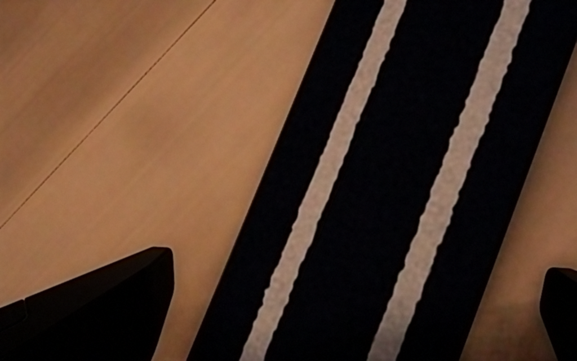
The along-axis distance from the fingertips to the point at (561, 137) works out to three centimetres.
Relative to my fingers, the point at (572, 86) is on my right.
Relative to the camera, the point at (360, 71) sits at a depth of eleven centimetres.
